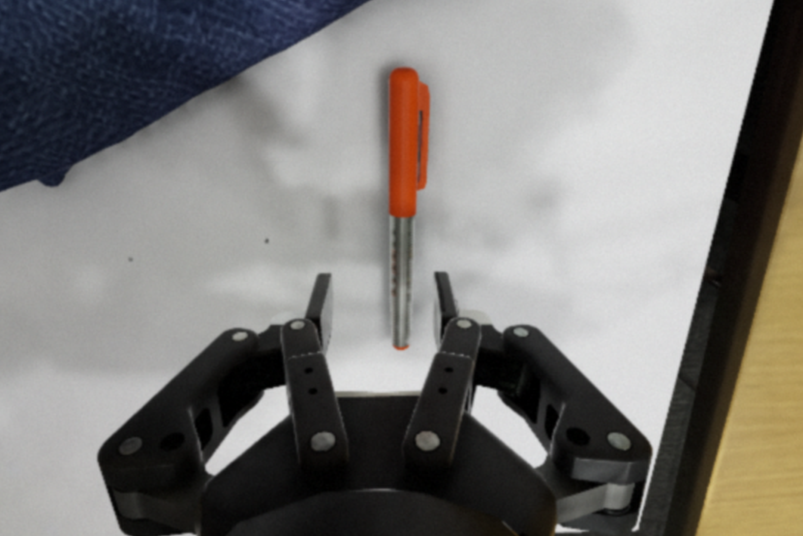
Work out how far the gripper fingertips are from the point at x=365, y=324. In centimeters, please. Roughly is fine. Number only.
5

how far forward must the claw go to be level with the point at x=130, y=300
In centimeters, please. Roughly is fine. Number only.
3

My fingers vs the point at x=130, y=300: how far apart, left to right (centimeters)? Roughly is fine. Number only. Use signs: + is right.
-13

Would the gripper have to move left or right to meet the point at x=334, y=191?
left

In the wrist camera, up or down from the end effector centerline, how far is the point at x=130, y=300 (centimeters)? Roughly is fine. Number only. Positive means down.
+2

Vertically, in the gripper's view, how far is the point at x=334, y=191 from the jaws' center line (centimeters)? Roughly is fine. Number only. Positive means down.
-4

